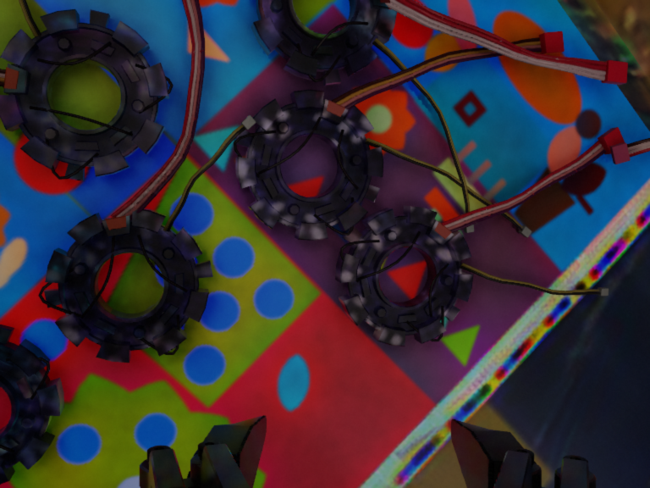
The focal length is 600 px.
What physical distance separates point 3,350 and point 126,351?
0.154ft

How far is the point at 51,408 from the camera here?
0.800 ft

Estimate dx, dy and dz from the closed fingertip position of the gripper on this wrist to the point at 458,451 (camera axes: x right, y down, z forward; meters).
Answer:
(0.034, 0.004, -0.019)

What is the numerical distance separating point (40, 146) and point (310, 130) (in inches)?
4.21

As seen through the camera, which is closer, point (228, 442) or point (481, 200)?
point (228, 442)

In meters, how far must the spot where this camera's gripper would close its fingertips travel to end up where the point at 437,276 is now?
0.080

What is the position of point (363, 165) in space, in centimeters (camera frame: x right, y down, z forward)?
(1.7, -3.5, 26.8)

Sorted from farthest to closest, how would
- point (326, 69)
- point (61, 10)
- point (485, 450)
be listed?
point (326, 69) > point (61, 10) > point (485, 450)

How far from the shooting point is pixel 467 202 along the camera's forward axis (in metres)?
0.278

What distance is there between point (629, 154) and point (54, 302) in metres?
0.270

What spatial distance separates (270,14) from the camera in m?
0.253

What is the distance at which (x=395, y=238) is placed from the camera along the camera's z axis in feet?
0.887

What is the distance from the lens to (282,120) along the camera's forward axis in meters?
0.258

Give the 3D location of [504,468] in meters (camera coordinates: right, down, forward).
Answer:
(0.042, 0.053, 0.142)

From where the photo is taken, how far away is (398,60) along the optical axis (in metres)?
0.263

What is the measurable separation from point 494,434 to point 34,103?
0.208m

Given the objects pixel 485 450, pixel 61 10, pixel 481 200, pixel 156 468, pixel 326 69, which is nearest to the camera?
pixel 156 468

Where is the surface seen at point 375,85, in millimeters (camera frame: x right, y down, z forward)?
(22, -68, 261)

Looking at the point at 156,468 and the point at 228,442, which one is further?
the point at 228,442

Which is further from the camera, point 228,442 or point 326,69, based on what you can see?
point 326,69

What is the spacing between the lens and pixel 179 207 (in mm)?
247

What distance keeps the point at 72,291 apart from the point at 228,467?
136mm

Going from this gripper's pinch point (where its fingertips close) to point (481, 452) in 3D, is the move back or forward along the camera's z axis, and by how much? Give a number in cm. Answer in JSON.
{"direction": "back", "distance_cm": 5.5}

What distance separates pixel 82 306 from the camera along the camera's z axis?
246 mm

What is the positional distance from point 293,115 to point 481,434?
14.8 centimetres

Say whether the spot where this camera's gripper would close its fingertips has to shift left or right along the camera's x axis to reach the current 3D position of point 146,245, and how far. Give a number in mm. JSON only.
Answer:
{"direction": "left", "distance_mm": 87}

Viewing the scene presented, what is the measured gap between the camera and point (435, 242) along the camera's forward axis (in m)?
0.279
